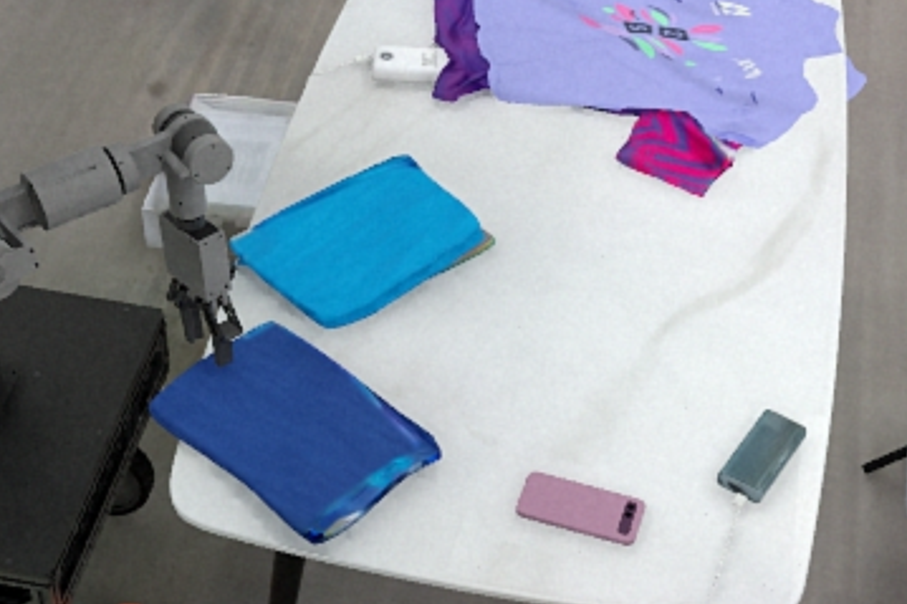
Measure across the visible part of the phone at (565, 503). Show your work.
True span ~ 16.2 cm
Edges: (520, 491), (641, 524)
Apparent span = sqrt((641 - 520)**2 + (524 - 491)**2) = 125 px
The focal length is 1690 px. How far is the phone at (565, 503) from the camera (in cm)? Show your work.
Distance = focal length * true span / apparent span = 1690 * 16.2 / 125 = 219.0 cm
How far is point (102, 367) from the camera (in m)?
2.685
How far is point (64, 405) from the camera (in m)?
2.624
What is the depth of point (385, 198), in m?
2.504
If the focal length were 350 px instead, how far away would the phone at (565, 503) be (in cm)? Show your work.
Distance = focal length * true span / apparent span = 350 * 16.2 / 125 = 45.4 cm
